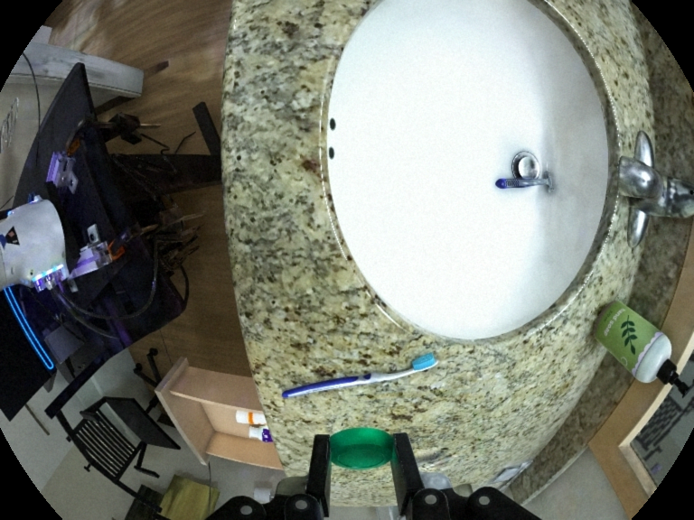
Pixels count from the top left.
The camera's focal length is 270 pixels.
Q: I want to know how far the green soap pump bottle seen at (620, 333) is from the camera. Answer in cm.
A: Maybe 20.0 centimeters.
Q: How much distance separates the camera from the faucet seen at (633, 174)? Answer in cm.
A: About 12.5 centimeters from the camera.
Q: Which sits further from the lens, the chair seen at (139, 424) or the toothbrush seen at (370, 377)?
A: I think the chair.
